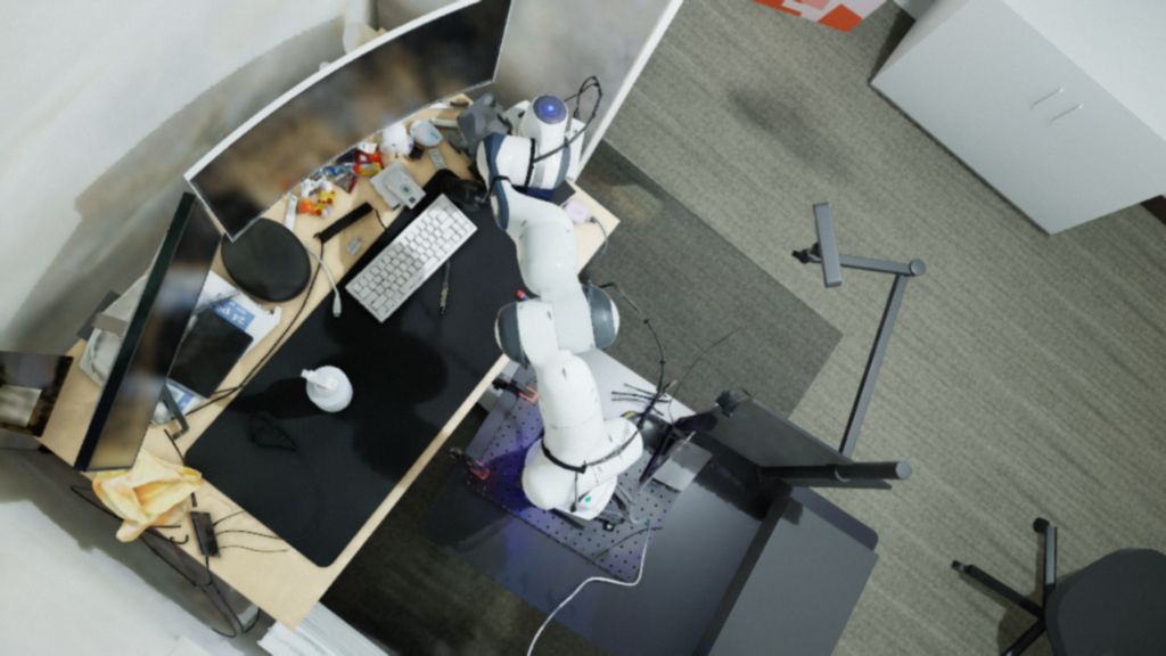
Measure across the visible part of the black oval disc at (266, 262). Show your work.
True span ≈ 17.1 cm
Endpoints: (231, 278), (304, 246)
Span in pixels = √((304 − 231)² + (278 − 246)²) = 80 px
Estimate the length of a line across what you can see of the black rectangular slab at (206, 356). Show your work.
True span ≈ 16.6 cm
Endpoints: (186, 387), (230, 322)
Span in pixels = √((230 − 186)² + (387 − 322)²) = 78 px
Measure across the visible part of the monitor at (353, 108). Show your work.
True span ≈ 71.3 cm
Endpoints: (202, 201), (509, 13)
Span in pixels = √((509 − 202)² + (201 − 13)²) = 360 px
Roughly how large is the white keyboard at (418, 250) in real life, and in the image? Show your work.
True span ≈ 31.9 cm
Endpoints: (363, 305), (459, 210)
Span in pixels = √((459 − 363)² + (305 − 210)²) = 135 px
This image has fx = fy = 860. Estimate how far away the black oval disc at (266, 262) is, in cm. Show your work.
Depth = focal length × true span / span in pixels = 860 × 17.1 / 80 = 183.8 cm
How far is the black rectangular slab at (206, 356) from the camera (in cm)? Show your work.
Depth = focal length × true span / span in pixels = 860 × 16.6 / 78 = 183.0 cm
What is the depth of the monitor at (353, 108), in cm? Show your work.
Depth = focal length × true span / span in pixels = 860 × 71.3 / 360 = 170.3 cm
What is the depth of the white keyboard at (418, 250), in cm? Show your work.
Depth = focal length × true span / span in pixels = 860 × 31.9 / 135 = 203.2 cm
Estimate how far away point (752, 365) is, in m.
2.996
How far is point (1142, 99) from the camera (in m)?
2.624
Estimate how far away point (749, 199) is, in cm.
309.7
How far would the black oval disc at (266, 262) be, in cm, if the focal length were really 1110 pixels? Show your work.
Depth = focal length × true span / span in pixels = 1110 × 17.1 / 80 = 237.3 cm
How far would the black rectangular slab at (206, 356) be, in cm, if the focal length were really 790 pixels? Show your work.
Depth = focal length × true span / span in pixels = 790 × 16.6 / 78 = 168.1 cm
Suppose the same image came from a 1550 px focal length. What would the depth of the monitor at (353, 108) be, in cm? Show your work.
Depth = focal length × true span / span in pixels = 1550 × 71.3 / 360 = 307.0 cm
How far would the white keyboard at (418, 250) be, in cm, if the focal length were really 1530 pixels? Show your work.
Depth = focal length × true span / span in pixels = 1530 × 31.9 / 135 = 361.5 cm
